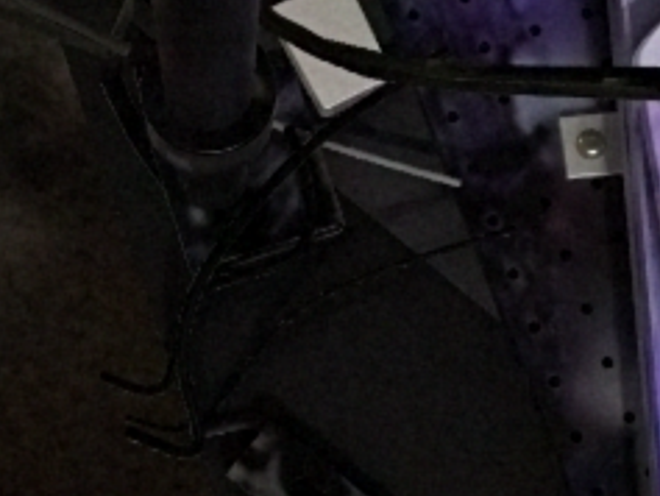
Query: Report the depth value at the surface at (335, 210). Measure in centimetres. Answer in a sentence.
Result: The surface at (335, 210) appears at a camera distance of 74.0 cm.
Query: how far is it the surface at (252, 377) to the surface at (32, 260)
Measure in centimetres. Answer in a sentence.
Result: The distance of the surface at (252, 377) from the surface at (32, 260) is about 76.9 cm.
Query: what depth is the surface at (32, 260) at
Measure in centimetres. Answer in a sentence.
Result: In camera coordinates, the surface at (32, 260) has a depth of 147.2 cm.
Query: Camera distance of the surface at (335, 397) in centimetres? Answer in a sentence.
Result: The camera is separated from the surface at (335, 397) by 74.0 cm.
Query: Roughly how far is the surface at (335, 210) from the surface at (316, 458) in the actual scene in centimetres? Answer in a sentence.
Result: The Euclidean distance from the surface at (335, 210) to the surface at (316, 458) measures 10.9 cm.
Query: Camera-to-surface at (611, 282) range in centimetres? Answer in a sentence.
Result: From where the picture was taken, the surface at (611, 282) is about 74.2 cm away.
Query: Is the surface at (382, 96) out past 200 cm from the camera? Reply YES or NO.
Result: NO
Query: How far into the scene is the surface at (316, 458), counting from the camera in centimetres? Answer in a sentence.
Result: The surface at (316, 458) is at a depth of 72.0 cm.
